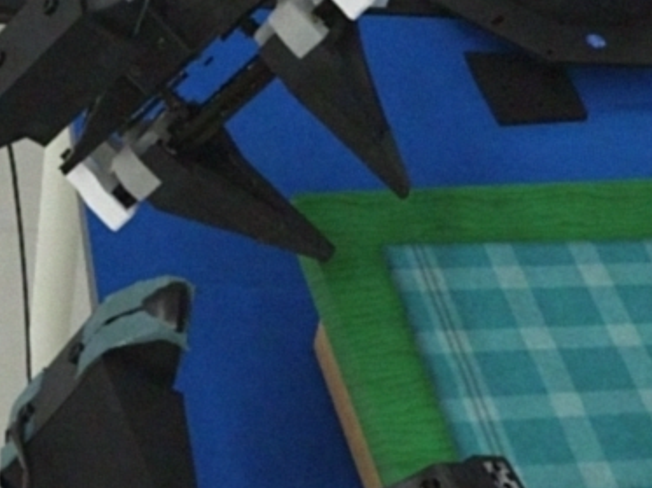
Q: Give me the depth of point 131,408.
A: about 49 cm
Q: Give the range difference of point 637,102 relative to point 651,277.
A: about 27 cm
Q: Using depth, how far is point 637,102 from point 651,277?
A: about 29 cm
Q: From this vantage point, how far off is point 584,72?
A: about 109 cm
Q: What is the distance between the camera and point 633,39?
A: about 107 cm
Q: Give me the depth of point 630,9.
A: about 107 cm
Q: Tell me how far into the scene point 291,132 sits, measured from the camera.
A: about 99 cm
